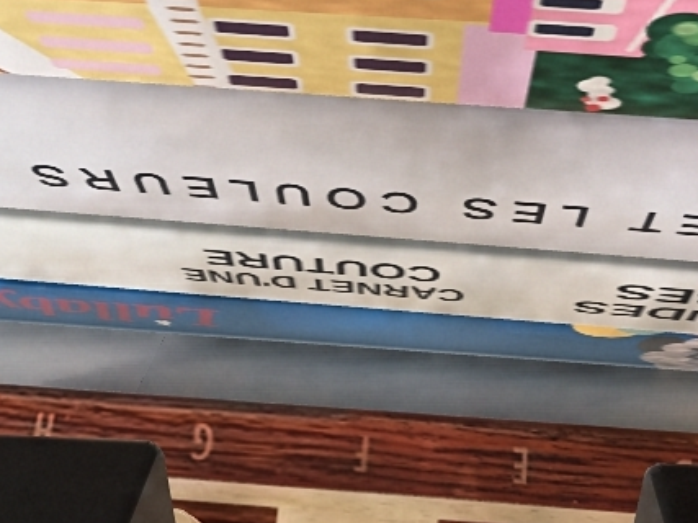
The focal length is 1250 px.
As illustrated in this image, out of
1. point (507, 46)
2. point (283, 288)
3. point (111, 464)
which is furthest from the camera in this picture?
point (283, 288)

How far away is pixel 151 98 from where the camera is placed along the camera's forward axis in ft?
0.595

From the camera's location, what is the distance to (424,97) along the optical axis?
0.172 meters

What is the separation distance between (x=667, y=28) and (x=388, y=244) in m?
0.080

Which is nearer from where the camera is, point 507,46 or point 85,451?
point 85,451

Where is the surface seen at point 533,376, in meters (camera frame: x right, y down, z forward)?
(0.041, 0.025, 0.276)

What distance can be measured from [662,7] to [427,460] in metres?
0.120

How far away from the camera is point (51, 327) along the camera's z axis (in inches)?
11.17

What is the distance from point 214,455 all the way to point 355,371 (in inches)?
1.81

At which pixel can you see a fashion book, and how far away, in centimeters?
(579,278), 22.1 centimeters

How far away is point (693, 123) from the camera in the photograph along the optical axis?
6.83 inches

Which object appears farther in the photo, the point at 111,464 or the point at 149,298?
the point at 149,298

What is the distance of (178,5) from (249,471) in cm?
11.3

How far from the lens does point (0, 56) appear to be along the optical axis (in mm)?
172

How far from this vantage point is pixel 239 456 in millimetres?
243

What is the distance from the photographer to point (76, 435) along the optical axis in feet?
0.804

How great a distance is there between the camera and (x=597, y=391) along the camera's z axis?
0.900ft

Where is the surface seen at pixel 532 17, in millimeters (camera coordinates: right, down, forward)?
(22, -30, 150)
